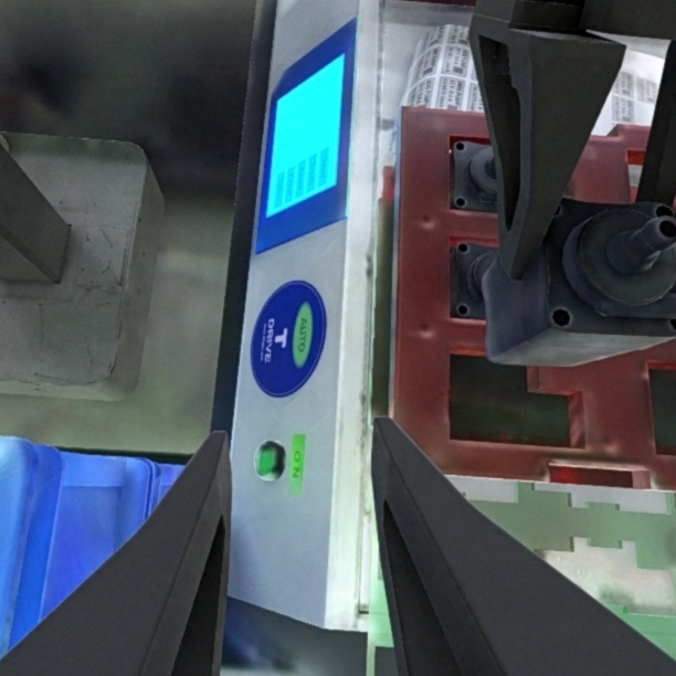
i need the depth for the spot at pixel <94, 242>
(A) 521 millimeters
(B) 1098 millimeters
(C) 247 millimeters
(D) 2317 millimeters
(B)
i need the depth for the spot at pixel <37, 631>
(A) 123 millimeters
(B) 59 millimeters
(B)
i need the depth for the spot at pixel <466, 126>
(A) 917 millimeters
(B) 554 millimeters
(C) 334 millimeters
(C)
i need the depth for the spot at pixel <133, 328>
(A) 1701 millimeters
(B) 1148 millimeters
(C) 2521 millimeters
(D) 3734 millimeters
(B)
